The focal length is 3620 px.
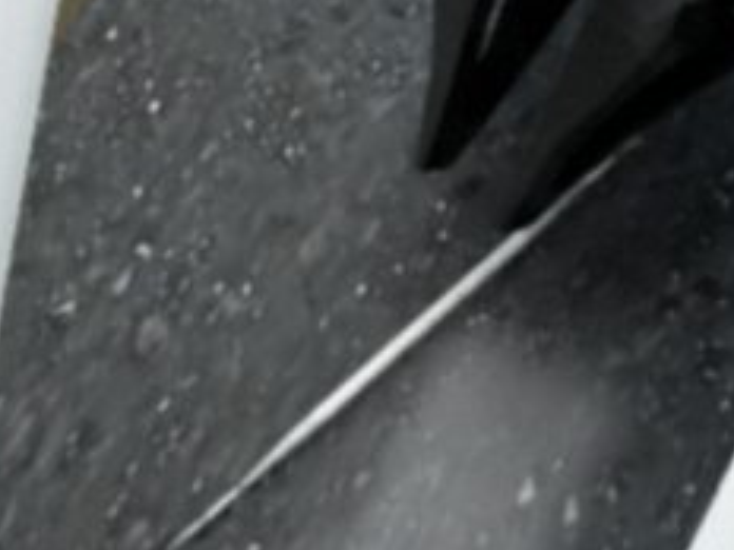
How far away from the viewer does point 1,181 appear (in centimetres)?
53.7

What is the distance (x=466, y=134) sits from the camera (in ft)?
2.963

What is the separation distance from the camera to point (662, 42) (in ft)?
2.730

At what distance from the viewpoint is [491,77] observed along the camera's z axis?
89.9cm

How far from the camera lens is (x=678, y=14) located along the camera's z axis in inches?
32.64

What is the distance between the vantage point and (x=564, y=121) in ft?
2.813
